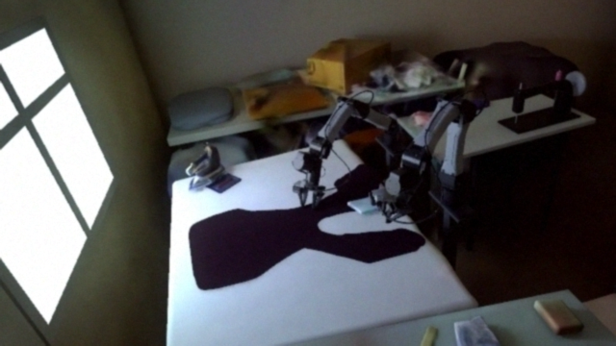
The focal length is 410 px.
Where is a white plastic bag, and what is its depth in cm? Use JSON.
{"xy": [404, 71], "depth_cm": 261.6}
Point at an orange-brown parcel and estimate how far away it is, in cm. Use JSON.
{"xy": [265, 104], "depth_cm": 255.6}
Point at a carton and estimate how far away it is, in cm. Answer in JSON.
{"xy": [359, 64], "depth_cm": 260.7}
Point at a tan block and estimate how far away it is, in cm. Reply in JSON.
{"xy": [566, 324], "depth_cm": 107.6}
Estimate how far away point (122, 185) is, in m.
2.092
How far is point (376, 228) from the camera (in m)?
1.522
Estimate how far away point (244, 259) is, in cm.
147.1
